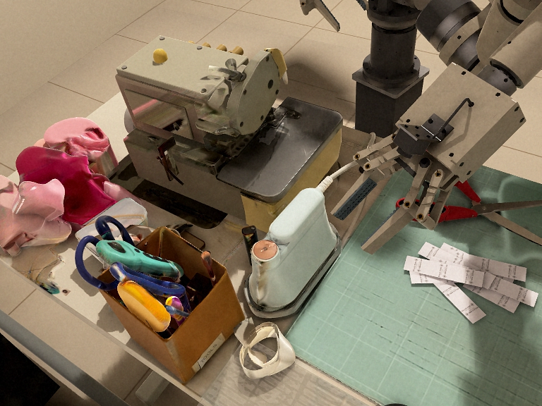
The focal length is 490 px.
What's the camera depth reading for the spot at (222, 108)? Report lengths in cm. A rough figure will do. 68 centimetres
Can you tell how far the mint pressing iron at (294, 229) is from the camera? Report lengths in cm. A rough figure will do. 63 centimetres
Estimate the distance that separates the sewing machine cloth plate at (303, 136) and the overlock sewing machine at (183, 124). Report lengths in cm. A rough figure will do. 19 centimetres
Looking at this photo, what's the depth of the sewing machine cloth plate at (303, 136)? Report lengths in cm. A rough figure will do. 78 centimetres
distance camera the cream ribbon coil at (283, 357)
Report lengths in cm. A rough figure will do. 61 centimetres
